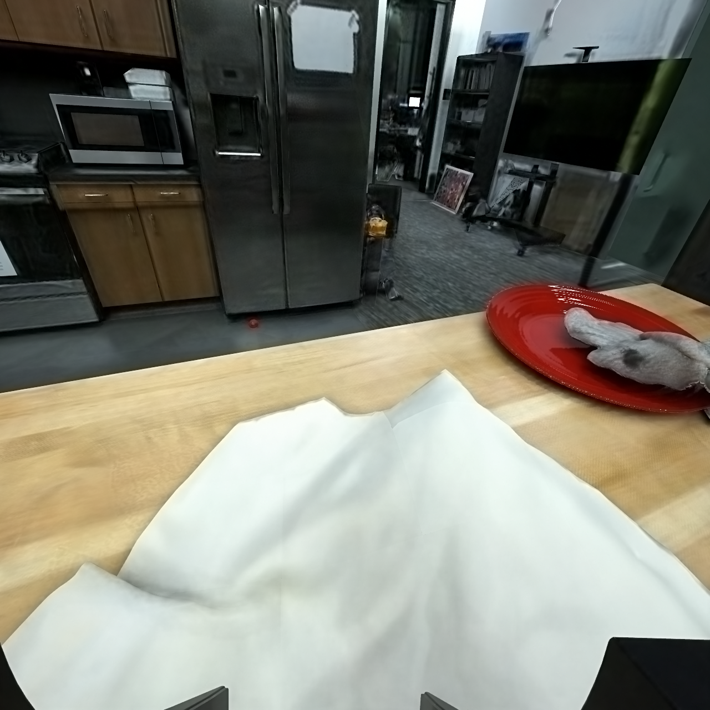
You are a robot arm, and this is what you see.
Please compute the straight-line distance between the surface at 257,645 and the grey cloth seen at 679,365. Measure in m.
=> 0.416 m
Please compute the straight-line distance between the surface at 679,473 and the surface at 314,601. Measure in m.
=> 0.317 m
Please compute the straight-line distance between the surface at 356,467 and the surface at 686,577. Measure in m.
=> 0.194 m
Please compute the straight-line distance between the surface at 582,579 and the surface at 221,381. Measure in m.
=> 0.325 m
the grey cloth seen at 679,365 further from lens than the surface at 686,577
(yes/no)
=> yes
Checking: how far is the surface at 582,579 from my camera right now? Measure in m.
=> 0.182 m
